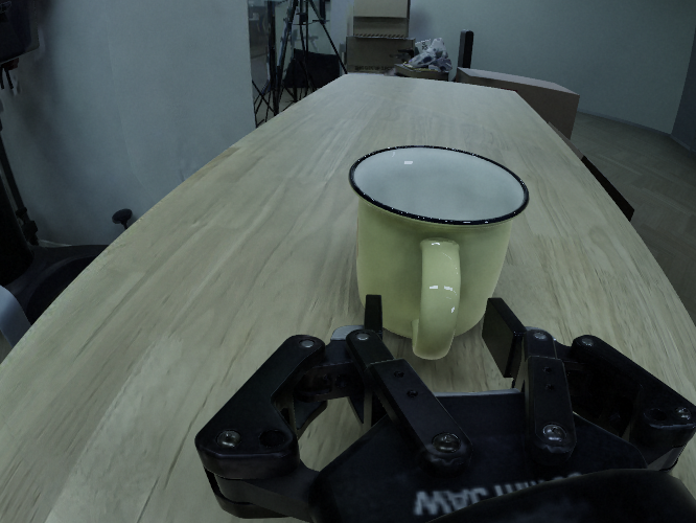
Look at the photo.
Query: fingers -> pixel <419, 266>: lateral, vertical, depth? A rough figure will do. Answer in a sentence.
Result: Move 1 centimeter left, 2 centimeters up and 1 centimeter forward.
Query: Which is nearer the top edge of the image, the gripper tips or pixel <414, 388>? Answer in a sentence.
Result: The gripper tips are closer to the top edge than pixel <414, 388>.
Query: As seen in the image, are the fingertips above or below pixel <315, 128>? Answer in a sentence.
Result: The fingertips appear below pixel <315, 128> in the image.
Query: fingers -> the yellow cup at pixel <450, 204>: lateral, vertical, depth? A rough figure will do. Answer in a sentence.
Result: Move 2 centimeters right, 4 centimeters up and 8 centimeters forward.
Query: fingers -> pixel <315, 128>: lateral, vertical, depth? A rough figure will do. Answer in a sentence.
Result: Move 12 centimeters left, 11 centimeters up and 41 centimeters forward.
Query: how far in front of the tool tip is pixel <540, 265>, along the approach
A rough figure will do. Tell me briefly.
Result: About 10 centimeters.
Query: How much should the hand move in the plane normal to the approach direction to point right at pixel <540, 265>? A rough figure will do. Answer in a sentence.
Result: To center pixel <540, 265> on the tool axis, the gripper moves 10 centimeters right and 1 centimeter down.
